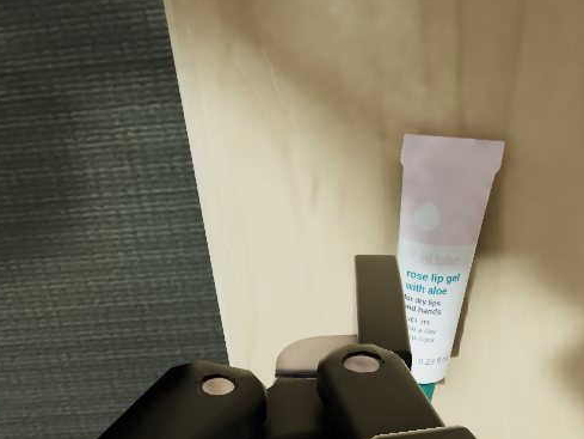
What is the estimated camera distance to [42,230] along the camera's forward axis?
1.14 m

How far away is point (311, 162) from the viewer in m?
0.23

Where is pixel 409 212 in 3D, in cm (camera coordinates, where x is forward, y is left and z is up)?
(23.0, -2.8, 0.2)

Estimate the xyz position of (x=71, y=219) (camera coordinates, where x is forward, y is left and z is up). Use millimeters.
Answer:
(1132, 258, 0)

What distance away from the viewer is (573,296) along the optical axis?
0.25 m

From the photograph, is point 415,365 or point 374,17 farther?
point 415,365

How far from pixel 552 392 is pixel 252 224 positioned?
0.09 meters

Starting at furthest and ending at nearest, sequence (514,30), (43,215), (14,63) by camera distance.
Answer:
(43,215) > (14,63) > (514,30)

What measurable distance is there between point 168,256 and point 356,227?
92.3cm

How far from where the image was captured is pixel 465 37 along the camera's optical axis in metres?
0.21

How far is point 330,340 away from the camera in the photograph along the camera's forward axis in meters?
0.14

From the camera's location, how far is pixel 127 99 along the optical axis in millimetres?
1055

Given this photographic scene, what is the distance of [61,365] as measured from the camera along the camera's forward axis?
123.8 cm

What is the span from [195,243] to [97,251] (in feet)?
0.39

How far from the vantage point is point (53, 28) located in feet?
3.35

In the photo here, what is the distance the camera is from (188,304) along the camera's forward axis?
1180mm

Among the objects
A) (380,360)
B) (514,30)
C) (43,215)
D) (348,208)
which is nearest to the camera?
(380,360)

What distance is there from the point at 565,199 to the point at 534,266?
2.0 cm

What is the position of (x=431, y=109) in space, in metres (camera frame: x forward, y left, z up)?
(0.224, -0.032, 0.025)

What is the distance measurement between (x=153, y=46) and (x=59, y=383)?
0.48 metres

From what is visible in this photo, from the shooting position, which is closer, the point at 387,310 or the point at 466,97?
the point at 387,310

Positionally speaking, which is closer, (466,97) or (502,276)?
(466,97)

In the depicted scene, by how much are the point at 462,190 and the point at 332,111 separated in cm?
3.6
